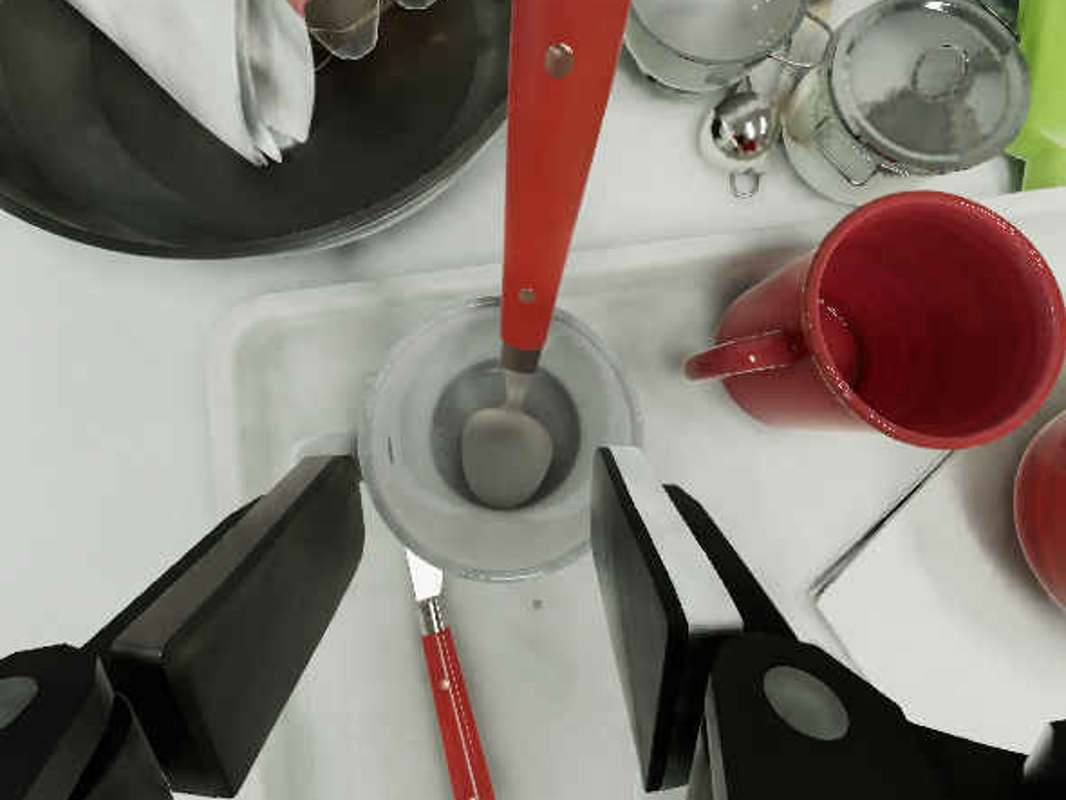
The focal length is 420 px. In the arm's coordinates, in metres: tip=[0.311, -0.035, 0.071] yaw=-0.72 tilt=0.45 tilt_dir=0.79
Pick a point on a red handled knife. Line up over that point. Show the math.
Red handled knife: pixel (456, 737)
Going straight down, the gripper lands at: (496, 452)
Offset right in the picture ≈ -0.018 m
Offset up in the picture ≈ -0.126 m
Picture right, in the arm's axes = (cos(yaw), sin(yaw)) = (cos(-0.72), sin(-0.72)) = (0.752, -0.659)
Picture up, in the arm's axes = (-sin(yaw), cos(yaw)) = (0.659, 0.752)
Move = offset right × picture right + offset up × picture up = -0.018 × (0.752, -0.659) + (-0.126) × (0.659, 0.752) = (-0.097, -0.083) m
Goal = tip + move = (0.311, -0.035) + (-0.097, -0.083) = (0.214, -0.118) m
Length of the move = √((-0.097)² + (-0.083)²) = 0.128 m
Lined up before the move (within 0.02 m)? 0.128 ≥ 0.02, so no
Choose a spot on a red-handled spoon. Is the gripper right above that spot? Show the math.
Red-handled spoon: pixel (555, 120)
Going straight down, the gripper lands at: (496, 452)
Offset right in the picture ≈ 0.013 m
Offset up in the picture ≈ 0.062 m
Picture right, in the arm's axes = (cos(yaw), sin(yaw)) = (cos(-0.72), sin(-0.72)) = (0.752, -0.659)
Picture up, in the arm's axes = (-sin(yaw), cos(yaw)) = (0.659, 0.752)
Move = offset right × picture right + offset up × picture up = 0.013 × (0.752, -0.659) + 0.062 × (0.659, 0.752) = (0.051, 0.038) m
Goal = tip + move = (0.311, -0.035) + (0.051, 0.038) = (0.362, 0.003) m
Length of the move = √(0.051² + 0.038²) = 0.064 m
Lined up (within 0.02 m)? 0.064 ≥ 0.02, so no
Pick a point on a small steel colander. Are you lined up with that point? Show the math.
Small steel colander: pixel (676, 31)
Going straight down, the gripper lands at: (496, 452)
Offset right in the picture ≈ 0.103 m
Offset up in the picture ≈ 0.239 m
Picture right, in the arm's axes = (cos(yaw), sin(yaw)) = (cos(-0.72), sin(-0.72)) = (0.752, -0.659)
Picture up, in the arm's axes = (-sin(yaw), cos(yaw)) = (0.659, 0.752)
Move = offset right × picture right + offset up × picture up = 0.103 × (0.752, -0.659) + 0.239 × (0.659, 0.752) = (0.235, 0.112) m
Goal = tip + move = (0.311, -0.035) + (0.235, 0.112) = (0.546, 0.077) m
Length of the move = √(0.235² + 0.112²) = 0.260 m
Lined up (within 0.02 m)? 0.260 ≥ 0.02, so no
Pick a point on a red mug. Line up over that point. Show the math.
Red mug: pixel (947, 271)
Going straight down, the gripper lands at: (496, 452)
Offset right in the picture ≈ 0.184 m
Offset up in the picture ≈ 0.074 m
Picture right, in the arm's axes = (cos(yaw), sin(yaw)) = (cos(-0.72), sin(-0.72)) = (0.752, -0.659)
Picture up, in the arm's axes = (-sin(yaw), cos(yaw)) = (0.659, 0.752)
Move = offset right × picture right + offset up × picture up = 0.184 × (0.752, -0.659) + 0.074 × (0.659, 0.752) = (0.187, -0.066) m
Goal = tip + move = (0.311, -0.035) + (0.187, -0.066) = (0.498, -0.101) m
Length of the move = √(0.187² + (-0.066)²) = 0.198 m
Lined up before the move (within 0.02 m)? 0.198 ≥ 0.02, so no
